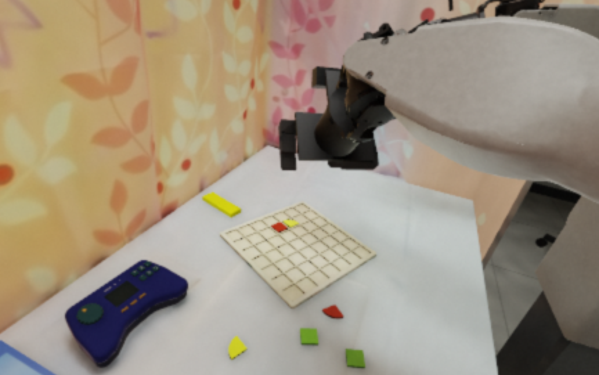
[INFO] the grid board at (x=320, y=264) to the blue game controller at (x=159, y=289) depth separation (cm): 13.1
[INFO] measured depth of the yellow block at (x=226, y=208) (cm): 71.8
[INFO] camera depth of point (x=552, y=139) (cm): 20.3
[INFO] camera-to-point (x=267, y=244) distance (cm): 64.4
